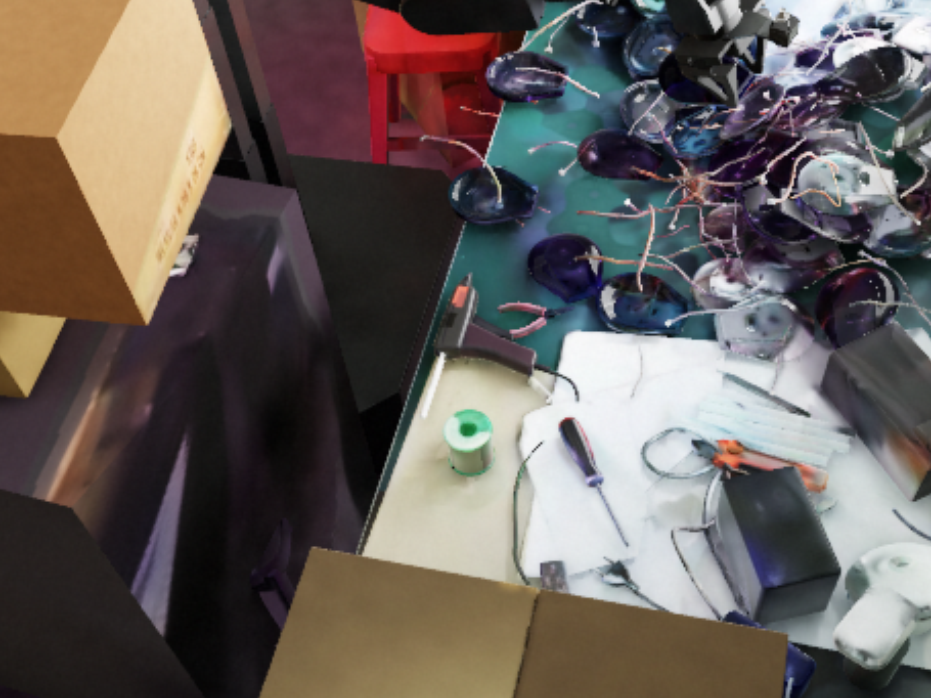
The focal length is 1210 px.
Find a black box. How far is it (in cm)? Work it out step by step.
Position in the image: (807, 568)
Opposite edges: (751, 472), (804, 615)
Size in pixels = √((804 − 751)² + (615 − 472)²) = 153 px
Actual size ≈ 15.7 cm
Depth = focal length × actual size / size in pixels = 1210 × 15.7 / 153 = 124.2 cm
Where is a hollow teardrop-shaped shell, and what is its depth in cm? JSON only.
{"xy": [485, 189], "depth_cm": 165.4}
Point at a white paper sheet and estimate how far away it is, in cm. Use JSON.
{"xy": [657, 400], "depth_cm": 143.5}
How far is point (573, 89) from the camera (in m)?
1.769
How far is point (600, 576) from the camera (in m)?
1.317
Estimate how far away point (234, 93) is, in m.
1.904
